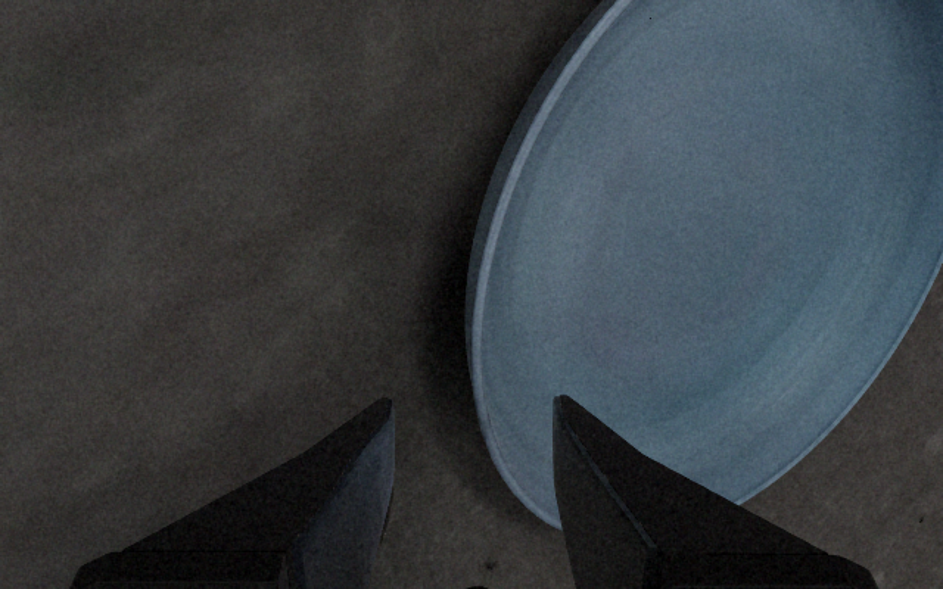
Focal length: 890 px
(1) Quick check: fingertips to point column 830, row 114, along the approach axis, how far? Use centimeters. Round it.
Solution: Roughly 12 cm.
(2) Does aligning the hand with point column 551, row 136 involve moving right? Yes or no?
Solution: Yes.
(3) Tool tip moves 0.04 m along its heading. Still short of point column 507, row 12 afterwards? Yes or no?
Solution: Yes.
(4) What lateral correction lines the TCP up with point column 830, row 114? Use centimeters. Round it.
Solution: 11 cm to the right.
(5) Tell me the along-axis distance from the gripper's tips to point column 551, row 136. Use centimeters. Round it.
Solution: Roughly 7 cm.
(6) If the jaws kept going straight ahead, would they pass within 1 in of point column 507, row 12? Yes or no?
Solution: No.
